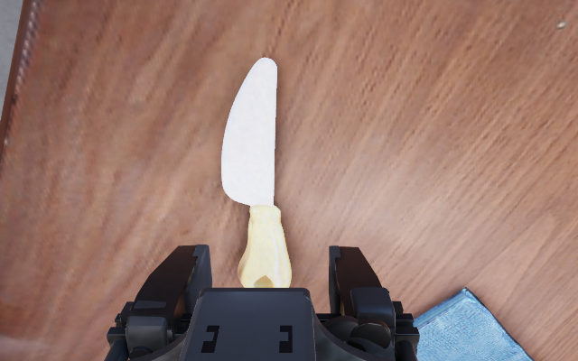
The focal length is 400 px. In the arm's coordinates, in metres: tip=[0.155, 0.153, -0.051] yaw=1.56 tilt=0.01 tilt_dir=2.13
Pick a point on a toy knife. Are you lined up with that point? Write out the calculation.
Toy knife: at (255, 154)
Where the gripper would land: (271, 221)
Error right in the picture ~ -0.007 m
Error up in the picture ~ 0.034 m
Picture right, in the arm's axes = (cos(yaw), sin(yaw)) = (cos(1.56), sin(1.56)) = (0.011, 1.000)
Picture up, in the arm's axes = (-sin(yaw), cos(yaw)) = (-1.000, 0.011)
Move = error right * picture right + error up * picture up = -0.007 * (0.011, 1.000) + 0.034 * (-1.000, 0.011) = (-0.034, -0.007) m
New position = tip + move = (0.155, 0.153) + (-0.034, -0.007) = (0.121, 0.146) m
Length of the move = sqrt((-0.034)**2 + (-0.007)**2) = 0.035 m
Lined up (within 0.02 m)? 0.035 >= 0.02, so no
